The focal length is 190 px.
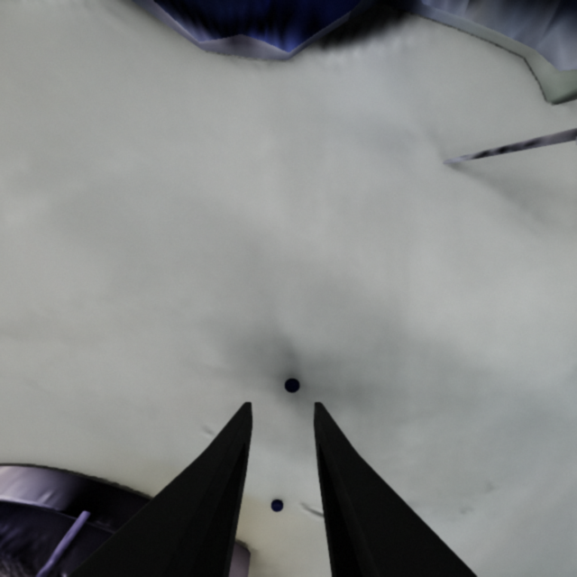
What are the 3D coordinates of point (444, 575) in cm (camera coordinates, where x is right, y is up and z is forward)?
(2.5, -4.5, 3.0)

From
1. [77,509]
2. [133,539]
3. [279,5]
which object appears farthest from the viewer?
[77,509]

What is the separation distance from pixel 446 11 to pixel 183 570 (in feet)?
0.581

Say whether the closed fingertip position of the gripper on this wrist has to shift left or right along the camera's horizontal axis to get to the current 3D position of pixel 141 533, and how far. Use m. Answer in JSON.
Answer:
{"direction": "left", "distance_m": 0.025}

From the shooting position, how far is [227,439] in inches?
2.46

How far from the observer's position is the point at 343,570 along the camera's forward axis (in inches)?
2.17

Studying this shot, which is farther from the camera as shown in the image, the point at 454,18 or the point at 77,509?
the point at 77,509

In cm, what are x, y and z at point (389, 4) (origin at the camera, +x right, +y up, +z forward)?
(3.8, 10.7, 7.2)

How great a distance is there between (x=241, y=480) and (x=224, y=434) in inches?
0.93

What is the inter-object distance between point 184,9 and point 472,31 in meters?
0.108

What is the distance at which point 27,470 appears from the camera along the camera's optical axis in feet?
0.410

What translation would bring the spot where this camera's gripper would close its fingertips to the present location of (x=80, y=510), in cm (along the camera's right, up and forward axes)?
(-12.5, -7.7, 2.6)

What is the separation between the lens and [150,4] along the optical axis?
0.224 feet

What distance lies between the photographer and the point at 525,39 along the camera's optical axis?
7.2 cm

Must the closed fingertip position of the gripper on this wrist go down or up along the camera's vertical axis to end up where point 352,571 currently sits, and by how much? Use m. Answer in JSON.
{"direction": "down", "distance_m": 0.022}

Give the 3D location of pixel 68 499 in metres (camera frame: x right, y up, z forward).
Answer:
(-0.136, -0.131, 0.119)

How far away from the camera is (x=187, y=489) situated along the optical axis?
45 millimetres

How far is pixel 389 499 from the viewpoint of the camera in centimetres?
4.2

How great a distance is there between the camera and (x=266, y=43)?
7.0 cm

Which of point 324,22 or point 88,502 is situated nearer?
point 324,22

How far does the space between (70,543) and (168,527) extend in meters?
0.158

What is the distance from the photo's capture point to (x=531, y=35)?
0.071m

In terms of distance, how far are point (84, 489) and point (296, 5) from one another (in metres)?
0.269

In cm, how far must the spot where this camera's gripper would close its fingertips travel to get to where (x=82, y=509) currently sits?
14.8

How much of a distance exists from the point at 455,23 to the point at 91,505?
0.308 meters

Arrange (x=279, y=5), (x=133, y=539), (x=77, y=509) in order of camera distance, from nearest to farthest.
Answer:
(x=133, y=539), (x=279, y=5), (x=77, y=509)

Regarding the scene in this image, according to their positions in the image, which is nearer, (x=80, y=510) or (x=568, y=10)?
(x=568, y=10)
